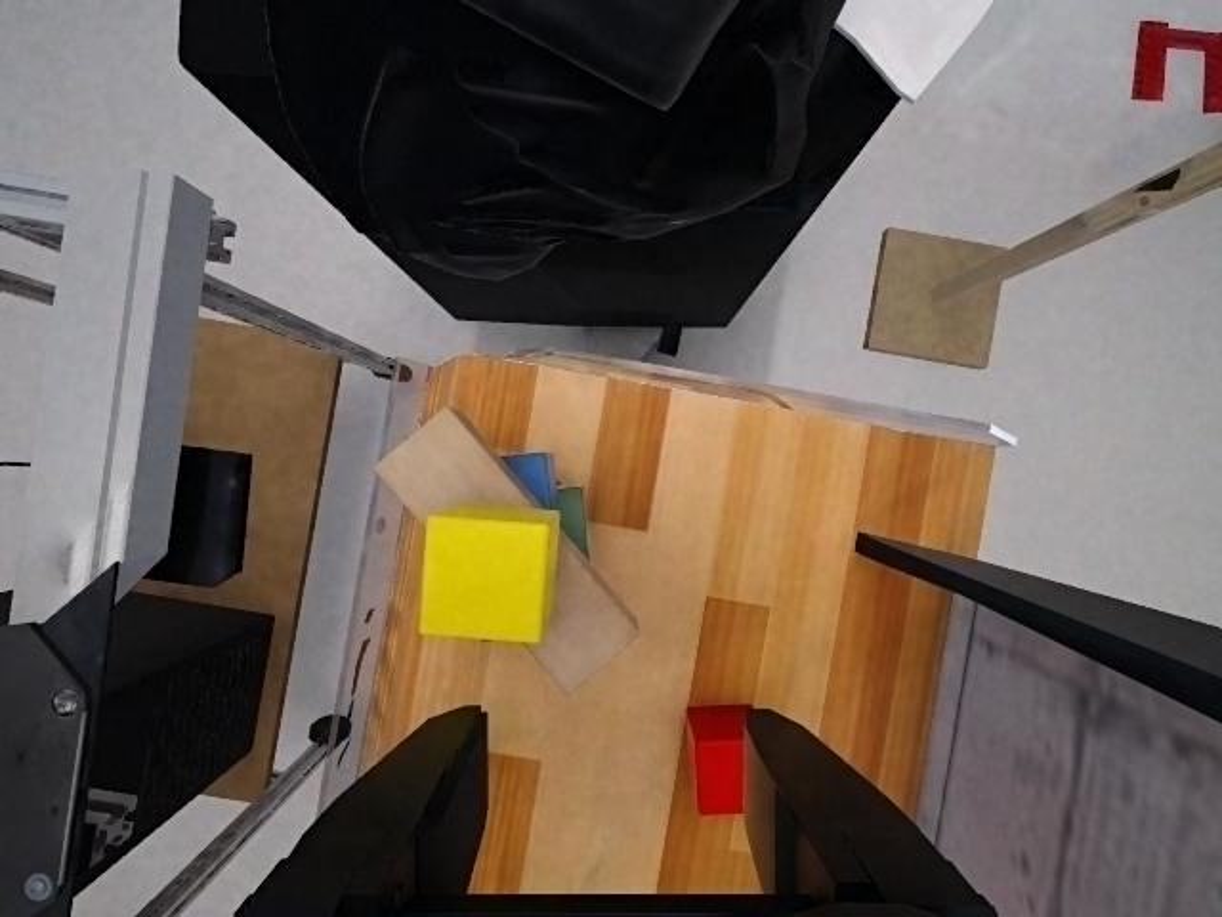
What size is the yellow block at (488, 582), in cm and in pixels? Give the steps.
Physical span ≈ 3.4 cm
Edges: (484, 639), (494, 506)
Span in pixels = √((494 - 484)² + (639 - 506)²) = 133 px
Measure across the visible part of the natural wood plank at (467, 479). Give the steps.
Physical span ≈ 3.1 cm
Edges: (418, 521), (498, 454)
Span in pixels = √((498 - 418)² + (521 - 454)²) = 104 px
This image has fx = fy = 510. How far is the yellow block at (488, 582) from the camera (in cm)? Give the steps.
Distance from the camera = focal length · physical span / span in pixels = 510 · 3.4 / 133 = 13.0 cm
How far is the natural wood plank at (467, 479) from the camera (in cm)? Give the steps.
Distance from the camera = focal length · physical span / span in pixels = 510 · 3.1 / 104 = 15.2 cm
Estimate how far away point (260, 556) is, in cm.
59.0
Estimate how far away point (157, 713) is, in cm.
43.6
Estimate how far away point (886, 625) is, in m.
0.228
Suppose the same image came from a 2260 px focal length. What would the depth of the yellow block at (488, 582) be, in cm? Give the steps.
Distance from the camera = focal length · physical span / span in pixels = 2260 · 3.4 / 133 = 57.8 cm
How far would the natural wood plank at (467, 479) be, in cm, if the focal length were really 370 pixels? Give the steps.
Distance from the camera = focal length · physical span / span in pixels = 370 · 3.1 / 104 = 11.0 cm
